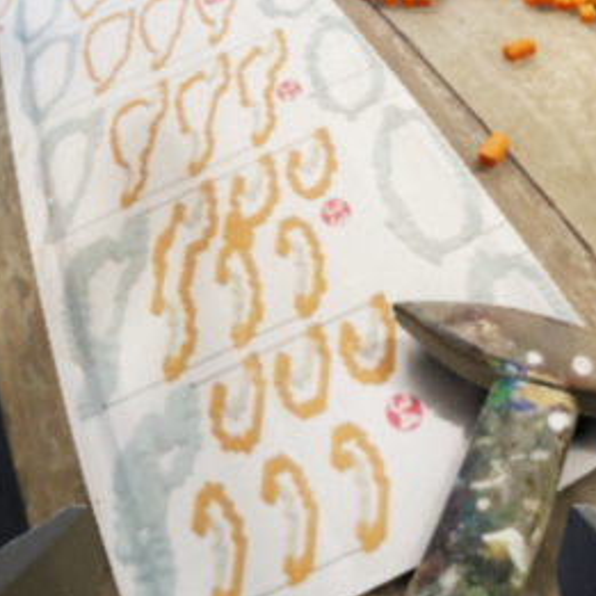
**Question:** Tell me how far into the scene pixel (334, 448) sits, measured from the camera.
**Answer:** 24.6 cm

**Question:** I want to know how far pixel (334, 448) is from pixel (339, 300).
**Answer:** 5.8 cm

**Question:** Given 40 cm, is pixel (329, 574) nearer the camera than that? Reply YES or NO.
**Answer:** YES

